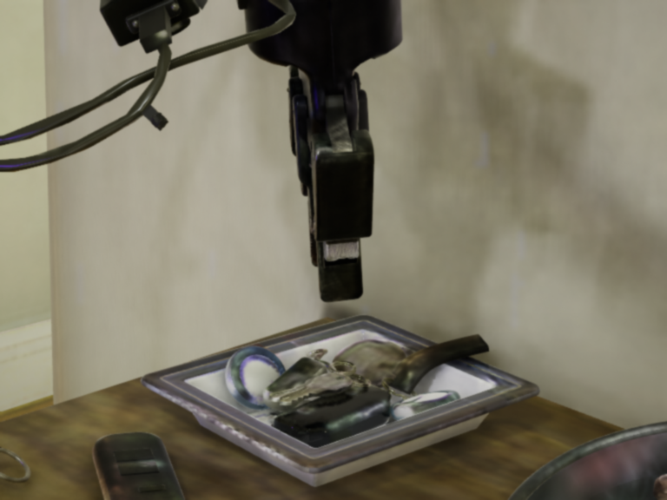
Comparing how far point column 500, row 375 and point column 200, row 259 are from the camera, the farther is point column 200, row 259.
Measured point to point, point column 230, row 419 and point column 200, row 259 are 32.0 cm apart.
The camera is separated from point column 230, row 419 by 77.9 cm.
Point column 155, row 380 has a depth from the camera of 82.4 cm.
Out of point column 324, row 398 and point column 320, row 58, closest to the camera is point column 320, row 58.
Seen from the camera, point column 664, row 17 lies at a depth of 78.4 cm.
